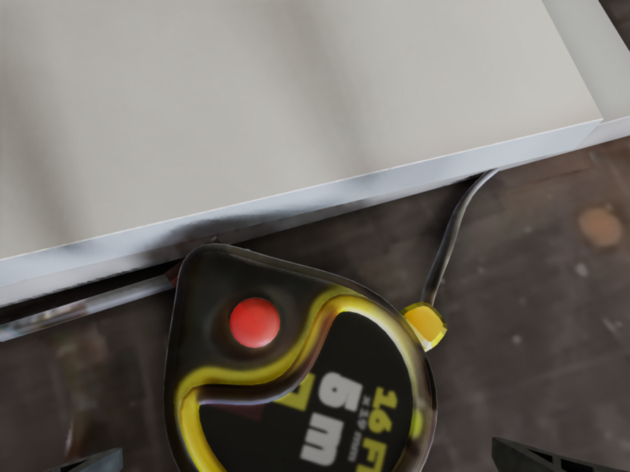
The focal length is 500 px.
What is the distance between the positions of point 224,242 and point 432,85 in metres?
0.083

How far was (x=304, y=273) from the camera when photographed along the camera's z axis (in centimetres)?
13.4

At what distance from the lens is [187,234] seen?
0.149 m

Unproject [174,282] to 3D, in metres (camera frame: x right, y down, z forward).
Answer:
(-0.040, 0.013, 0.144)

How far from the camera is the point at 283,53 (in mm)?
156

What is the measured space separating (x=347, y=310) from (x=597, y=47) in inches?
5.35

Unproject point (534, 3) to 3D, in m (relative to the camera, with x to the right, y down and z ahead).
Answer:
(0.071, -0.075, 0.163)

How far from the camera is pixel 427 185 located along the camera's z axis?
0.175 meters

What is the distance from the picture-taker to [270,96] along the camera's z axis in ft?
0.493

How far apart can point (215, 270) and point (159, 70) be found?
0.066 metres

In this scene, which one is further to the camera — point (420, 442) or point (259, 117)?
point (259, 117)

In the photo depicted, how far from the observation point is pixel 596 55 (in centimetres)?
17.9

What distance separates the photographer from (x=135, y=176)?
0.463 ft

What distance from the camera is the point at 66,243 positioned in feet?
0.441

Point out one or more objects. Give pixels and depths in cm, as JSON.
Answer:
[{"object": "black yellow tape measure", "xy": [326, 375], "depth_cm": 12.5}]

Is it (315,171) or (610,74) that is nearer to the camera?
(315,171)

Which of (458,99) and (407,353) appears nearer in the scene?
(407,353)

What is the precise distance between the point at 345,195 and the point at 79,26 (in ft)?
0.325
